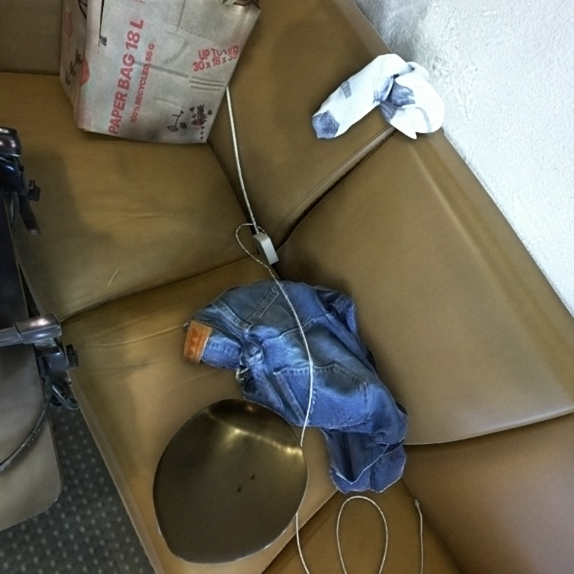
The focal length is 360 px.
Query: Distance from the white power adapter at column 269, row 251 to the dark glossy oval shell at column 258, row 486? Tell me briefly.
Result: Somewhere around 54cm.
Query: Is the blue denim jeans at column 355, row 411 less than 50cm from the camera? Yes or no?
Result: No
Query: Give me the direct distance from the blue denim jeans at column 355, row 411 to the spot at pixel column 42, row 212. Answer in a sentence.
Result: It comes to 73cm.
